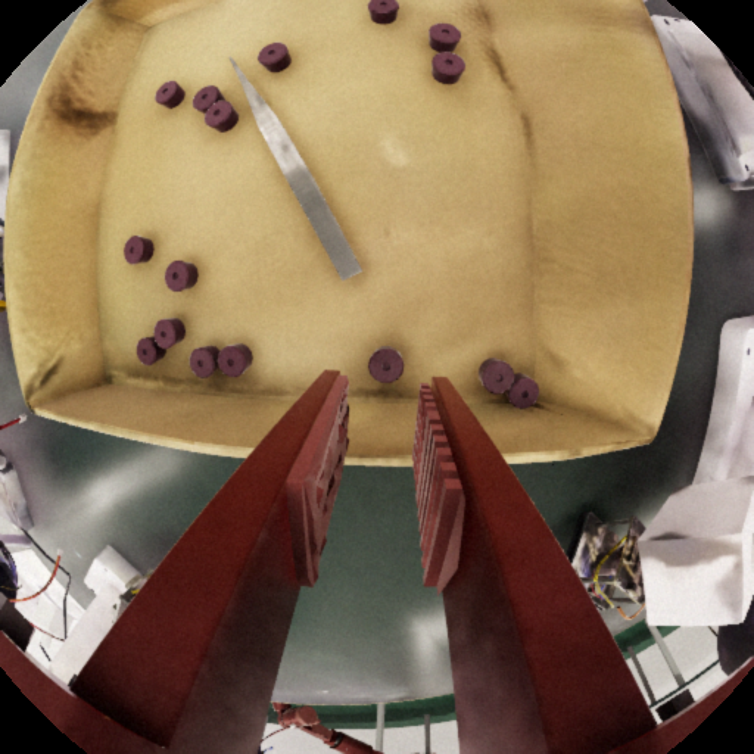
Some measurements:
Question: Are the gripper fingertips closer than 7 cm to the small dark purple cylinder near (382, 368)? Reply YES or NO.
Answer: YES

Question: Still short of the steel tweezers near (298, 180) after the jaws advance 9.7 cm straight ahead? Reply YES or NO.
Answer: NO

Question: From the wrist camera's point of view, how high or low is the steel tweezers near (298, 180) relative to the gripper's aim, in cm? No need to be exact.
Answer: up by 7 cm

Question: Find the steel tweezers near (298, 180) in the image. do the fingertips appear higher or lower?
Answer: lower

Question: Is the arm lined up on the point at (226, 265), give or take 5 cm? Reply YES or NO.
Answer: NO

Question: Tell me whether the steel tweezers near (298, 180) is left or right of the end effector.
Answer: left

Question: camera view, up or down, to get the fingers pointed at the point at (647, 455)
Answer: down

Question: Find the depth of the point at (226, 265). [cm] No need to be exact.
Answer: roughly 12 cm

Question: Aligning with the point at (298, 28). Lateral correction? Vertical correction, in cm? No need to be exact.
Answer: left by 4 cm and up by 16 cm

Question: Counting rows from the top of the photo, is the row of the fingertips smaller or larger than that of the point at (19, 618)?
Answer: smaller

